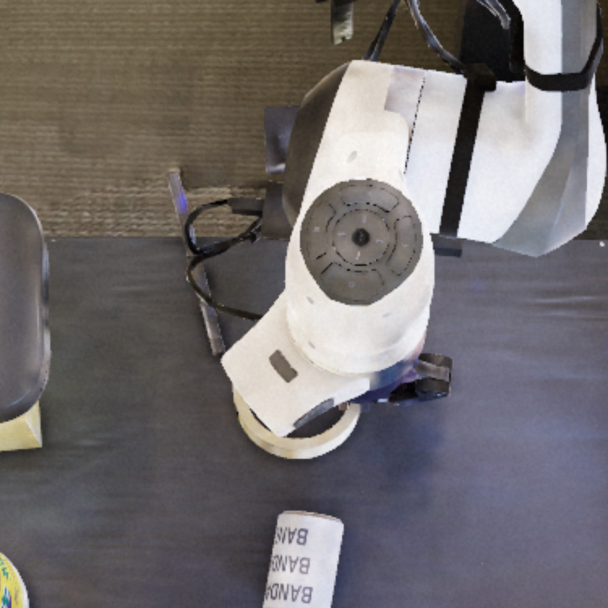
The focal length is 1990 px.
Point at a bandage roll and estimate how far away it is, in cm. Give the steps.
Location: (305, 561)
Edges: (270, 561), (335, 571)
Size in pixels = √((335 - 270)² + (571 - 561)²) = 66 px
Physical size ≈ 4.6 cm
Depth = focal length × physical size / size in pixels = 1990 × 4.6 / 66 = 138.7 cm
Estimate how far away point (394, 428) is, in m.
1.471
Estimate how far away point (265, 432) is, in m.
1.452
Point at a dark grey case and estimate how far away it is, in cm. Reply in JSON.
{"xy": [17, 370], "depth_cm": 134.8}
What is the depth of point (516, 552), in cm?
143.3
